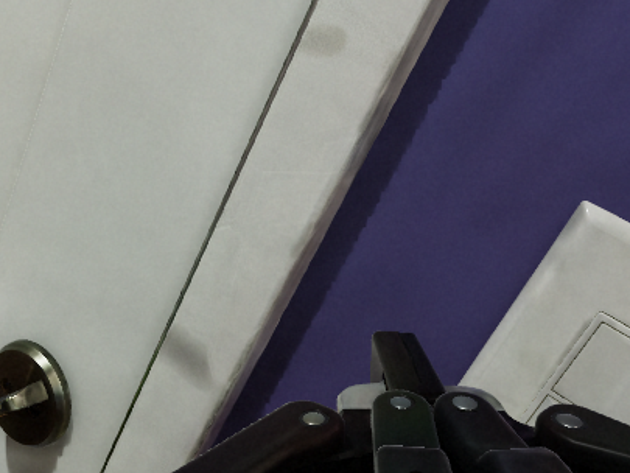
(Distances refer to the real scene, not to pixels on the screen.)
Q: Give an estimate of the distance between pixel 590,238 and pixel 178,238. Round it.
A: roughly 17 cm
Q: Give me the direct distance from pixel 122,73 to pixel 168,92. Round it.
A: roughly 3 cm
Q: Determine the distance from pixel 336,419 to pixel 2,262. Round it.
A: roughly 29 cm
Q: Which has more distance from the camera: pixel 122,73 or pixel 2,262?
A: pixel 2,262
